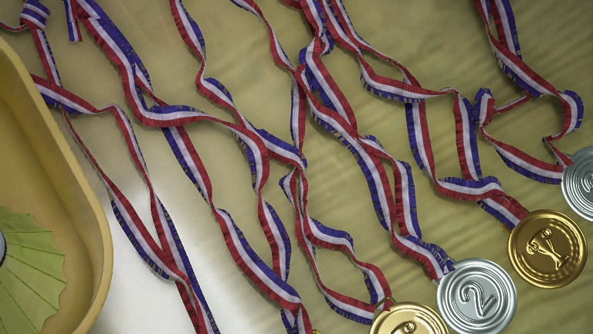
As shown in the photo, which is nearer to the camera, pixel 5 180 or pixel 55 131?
pixel 55 131

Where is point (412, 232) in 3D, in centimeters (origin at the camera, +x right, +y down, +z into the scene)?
(5.3, 3.0, 67.6)

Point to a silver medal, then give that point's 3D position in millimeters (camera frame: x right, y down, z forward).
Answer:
(472,284), at (80, 54, 672)

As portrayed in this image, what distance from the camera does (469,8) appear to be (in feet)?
2.341

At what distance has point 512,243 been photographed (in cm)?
67.9

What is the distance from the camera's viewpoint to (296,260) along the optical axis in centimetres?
67.3

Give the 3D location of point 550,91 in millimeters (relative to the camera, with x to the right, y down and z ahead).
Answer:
(119, -35, 688)

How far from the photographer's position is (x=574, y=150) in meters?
0.697

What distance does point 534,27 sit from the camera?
2.339 ft

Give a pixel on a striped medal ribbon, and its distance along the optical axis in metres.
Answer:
(193,38), 0.697 metres

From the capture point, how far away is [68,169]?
0.617 metres

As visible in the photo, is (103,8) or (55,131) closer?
(55,131)

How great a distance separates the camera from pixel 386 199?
2.231 feet

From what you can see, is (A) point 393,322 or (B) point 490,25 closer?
(A) point 393,322

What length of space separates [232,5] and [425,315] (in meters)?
0.174

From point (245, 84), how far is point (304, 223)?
7.5 centimetres

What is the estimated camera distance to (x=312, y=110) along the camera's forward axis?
2.230 feet

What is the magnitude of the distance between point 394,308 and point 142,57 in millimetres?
168

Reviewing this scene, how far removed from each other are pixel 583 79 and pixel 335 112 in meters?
0.126
